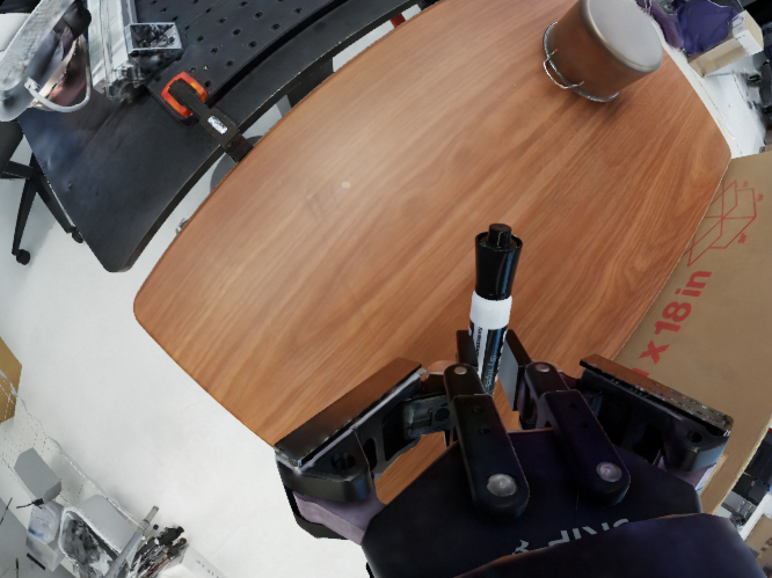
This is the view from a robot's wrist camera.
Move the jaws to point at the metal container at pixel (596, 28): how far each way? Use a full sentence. Centering the claw on the metal container at pixel (596, 28) means moving it 10 cm right and 21 cm up.
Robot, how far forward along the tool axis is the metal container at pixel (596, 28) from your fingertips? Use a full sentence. Only counting the approach direction, the metal container at pixel (596, 28) is forward of the fingertip plane by 10 cm.
